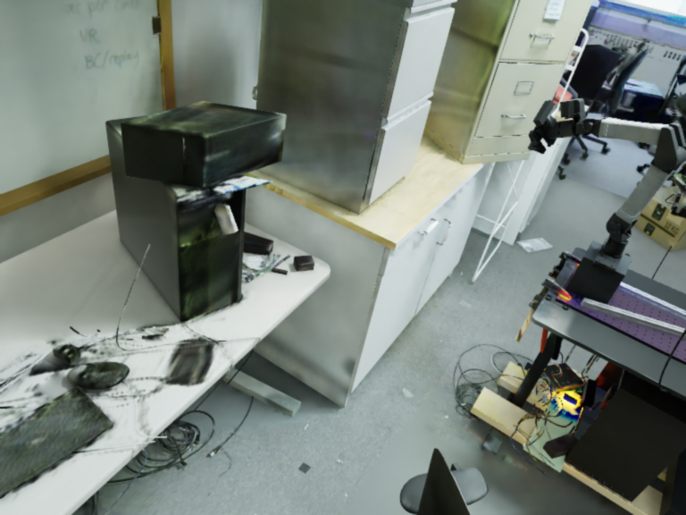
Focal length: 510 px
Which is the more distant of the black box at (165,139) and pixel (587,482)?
Pixel (587,482), I'd say.
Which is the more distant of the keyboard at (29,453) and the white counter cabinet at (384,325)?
The white counter cabinet, I'd say.
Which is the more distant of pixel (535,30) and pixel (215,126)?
Pixel (535,30), I'd say.
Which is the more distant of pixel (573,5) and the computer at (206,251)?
Pixel (573,5), I'd say.
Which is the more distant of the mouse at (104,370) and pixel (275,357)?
Pixel (275,357), I'd say.
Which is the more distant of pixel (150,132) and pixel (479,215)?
Pixel (479,215), I'd say.
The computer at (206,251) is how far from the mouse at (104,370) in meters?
roughly 0.38 meters
